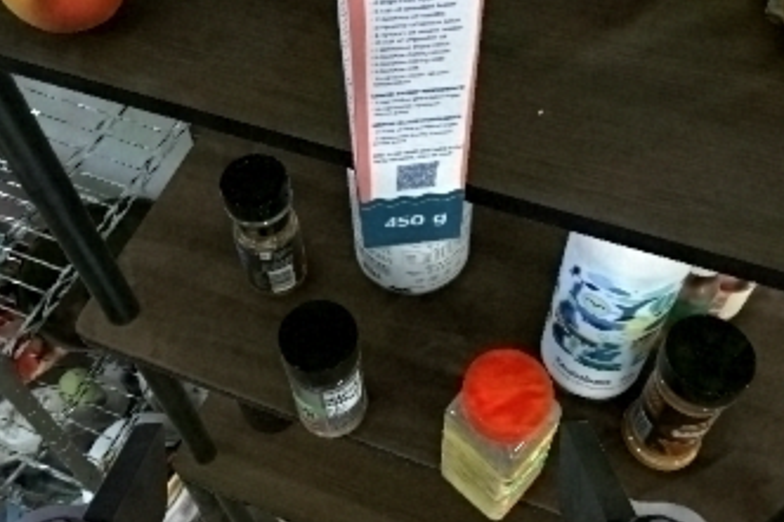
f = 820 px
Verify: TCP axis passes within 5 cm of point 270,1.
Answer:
no
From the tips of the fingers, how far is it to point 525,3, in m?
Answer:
~0.26 m
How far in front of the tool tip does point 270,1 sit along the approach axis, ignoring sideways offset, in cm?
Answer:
~24 cm
